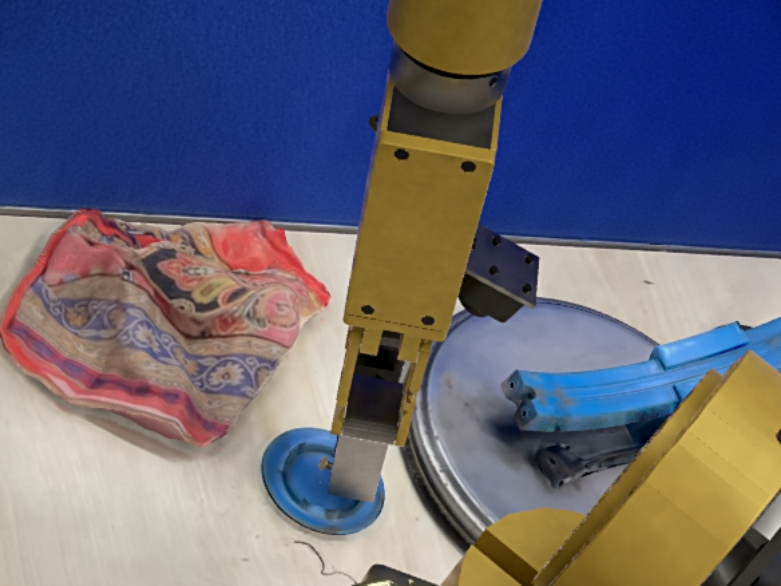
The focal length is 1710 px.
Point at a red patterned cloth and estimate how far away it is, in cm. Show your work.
Position in the image: (67, 320)
Edge pixels: (54, 231), (267, 381)
Span in pixels = sqrt((267 - 54)^2 + (381 - 231)^2) = 261 px
Physical span: about 12.1 cm
Distance = focal length * physical span / span in pixels = 1710 * 12.1 / 261 = 79.3 cm
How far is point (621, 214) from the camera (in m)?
0.961
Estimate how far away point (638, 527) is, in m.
0.276
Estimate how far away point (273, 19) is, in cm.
78.2
